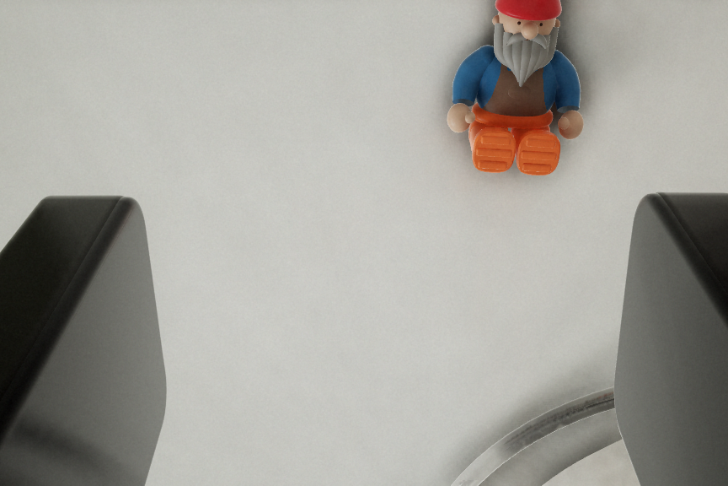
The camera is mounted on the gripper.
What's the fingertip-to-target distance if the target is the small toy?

9.3 cm in a straight line.

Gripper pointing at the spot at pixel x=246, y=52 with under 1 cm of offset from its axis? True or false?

false

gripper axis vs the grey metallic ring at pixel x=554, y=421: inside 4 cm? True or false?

false

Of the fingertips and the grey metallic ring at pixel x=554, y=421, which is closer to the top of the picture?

The fingertips are closer to the top edge than the grey metallic ring at pixel x=554, y=421.

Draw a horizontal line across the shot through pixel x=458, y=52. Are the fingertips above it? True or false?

False.

